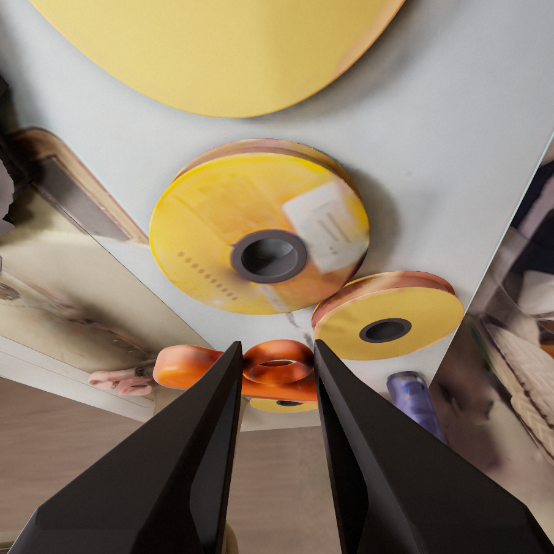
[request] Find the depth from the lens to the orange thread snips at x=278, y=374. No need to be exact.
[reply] About 13 centimeters from the camera.
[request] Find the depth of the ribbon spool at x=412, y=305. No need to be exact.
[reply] About 19 centimeters from the camera.
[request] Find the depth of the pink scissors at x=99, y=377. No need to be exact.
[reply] About 32 centimeters from the camera.
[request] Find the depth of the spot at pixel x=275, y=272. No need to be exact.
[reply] About 16 centimeters from the camera.
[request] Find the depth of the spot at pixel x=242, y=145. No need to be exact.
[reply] About 11 centimeters from the camera.
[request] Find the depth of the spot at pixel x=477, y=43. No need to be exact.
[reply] About 9 centimeters from the camera.
